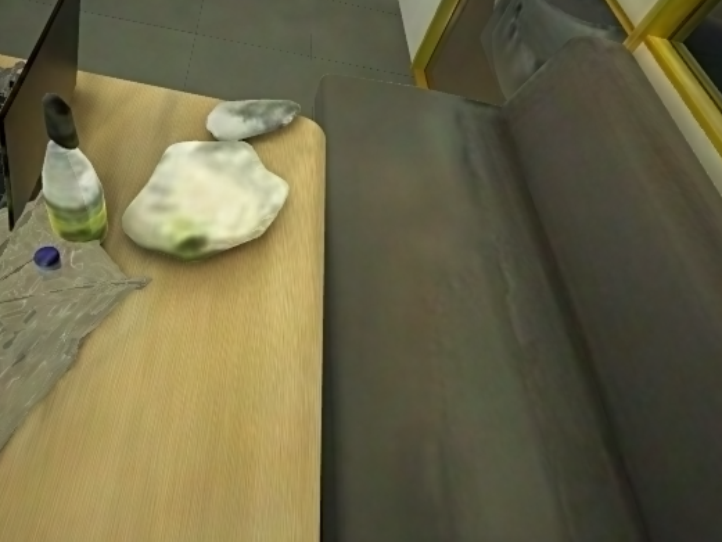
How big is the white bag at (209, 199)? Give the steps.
Real span ≈ 19.3 cm
Edge pixels: (171, 256), (248, 144)
Span in pixels = sqrt((248 - 171)^2 + (256 - 144)^2) = 136 px
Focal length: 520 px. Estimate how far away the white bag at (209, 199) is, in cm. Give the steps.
Distance from the camera = focal length * real span / span in pixels = 520 * 19.3 / 136 = 73.8 cm
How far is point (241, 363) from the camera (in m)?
0.630
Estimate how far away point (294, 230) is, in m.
0.768
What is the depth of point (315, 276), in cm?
72.9
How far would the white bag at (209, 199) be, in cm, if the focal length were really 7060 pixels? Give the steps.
Distance from the camera = focal length * real span / span in pixels = 7060 * 19.3 / 136 = 1001.9 cm
